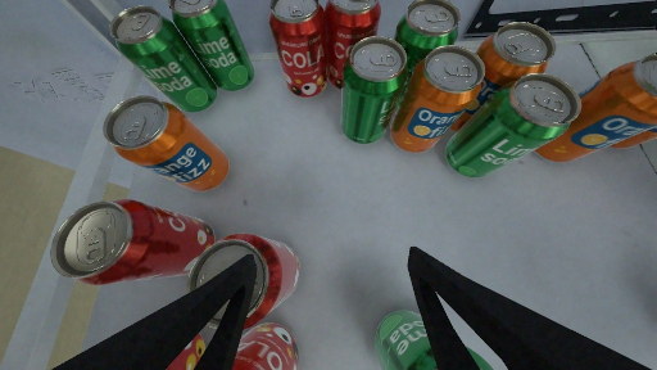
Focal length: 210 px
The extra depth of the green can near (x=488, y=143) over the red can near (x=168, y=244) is 3 cm.
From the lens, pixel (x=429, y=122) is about 22 cm away.
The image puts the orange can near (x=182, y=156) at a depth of 21 cm.
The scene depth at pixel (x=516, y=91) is 19 cm.
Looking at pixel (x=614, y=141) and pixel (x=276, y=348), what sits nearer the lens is pixel (x=276, y=348).
